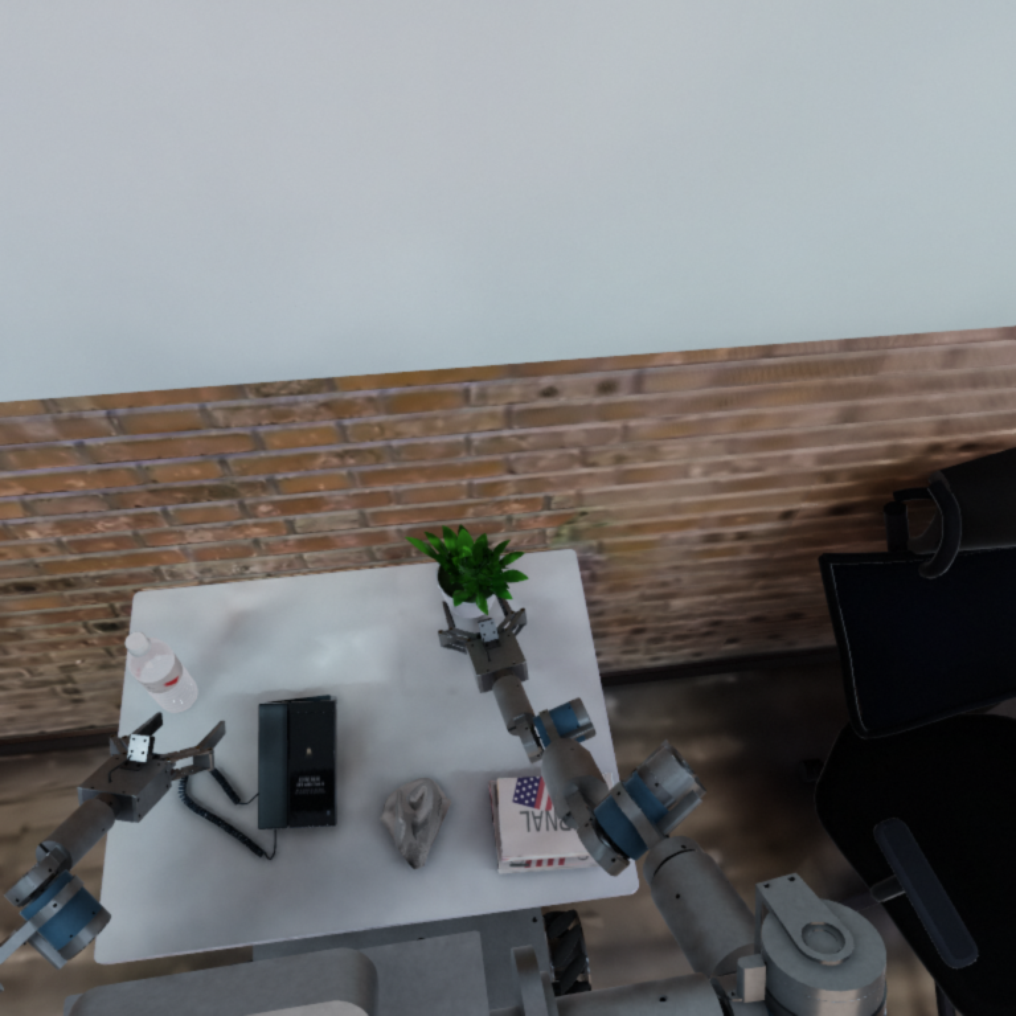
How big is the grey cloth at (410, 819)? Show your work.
Real size ≈ 12.1 cm
Endpoints: (398, 848), (429, 777)
Size in pixels = √((429 − 398)² + (848 − 777)²) = 77 px
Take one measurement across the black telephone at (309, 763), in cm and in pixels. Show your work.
Real size ≈ 19.6 cm
Endpoints: (302, 698), (317, 826)
Size in pixels = √((317 − 302)² + (826 − 698)²) = 129 px
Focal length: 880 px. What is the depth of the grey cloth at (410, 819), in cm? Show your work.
Distance from the camera = focal length × real size / size in pixels = 880 × 12.1 / 77 = 138.3 cm
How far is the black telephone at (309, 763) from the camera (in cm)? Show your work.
Distance from the camera = focal length × real size / size in pixels = 880 × 19.6 / 129 = 133.7 cm
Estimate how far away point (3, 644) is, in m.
1.727
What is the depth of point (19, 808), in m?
2.116
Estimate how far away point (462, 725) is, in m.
1.481
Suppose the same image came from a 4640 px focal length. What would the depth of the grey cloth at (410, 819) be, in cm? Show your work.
Distance from the camera = focal length × real size / size in pixels = 4640 × 12.1 / 77 = 729.1 cm
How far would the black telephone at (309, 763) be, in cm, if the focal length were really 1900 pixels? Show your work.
Distance from the camera = focal length × real size / size in pixels = 1900 × 19.6 / 129 = 288.7 cm
